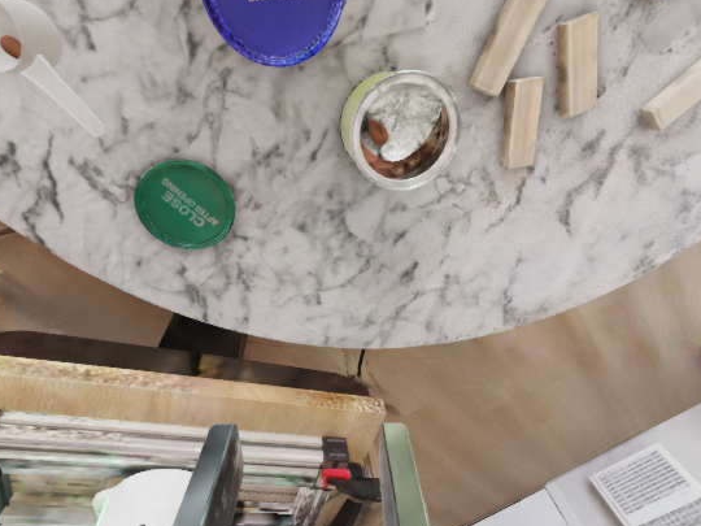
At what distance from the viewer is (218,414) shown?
496 mm

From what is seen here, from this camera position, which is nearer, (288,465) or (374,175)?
(374,175)

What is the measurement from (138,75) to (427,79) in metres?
0.22

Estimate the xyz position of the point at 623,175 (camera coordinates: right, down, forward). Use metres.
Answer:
(0.287, -0.092, 0.383)

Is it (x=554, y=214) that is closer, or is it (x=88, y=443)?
(x=554, y=214)

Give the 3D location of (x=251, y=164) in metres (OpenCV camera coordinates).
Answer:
(-0.091, -0.090, 0.317)

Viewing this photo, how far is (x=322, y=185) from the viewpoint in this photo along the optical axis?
33.6 cm

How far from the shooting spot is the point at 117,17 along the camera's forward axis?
0.829 feet

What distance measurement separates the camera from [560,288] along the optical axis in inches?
17.51

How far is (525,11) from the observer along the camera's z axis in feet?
0.92

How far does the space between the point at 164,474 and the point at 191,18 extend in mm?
515

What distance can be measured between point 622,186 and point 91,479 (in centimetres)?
81.3

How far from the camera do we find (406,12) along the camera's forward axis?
0.28 metres

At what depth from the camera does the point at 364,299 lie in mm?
407

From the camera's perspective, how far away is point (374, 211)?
35.7 cm

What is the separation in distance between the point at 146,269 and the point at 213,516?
0.33 metres

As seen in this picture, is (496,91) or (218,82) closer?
(218,82)
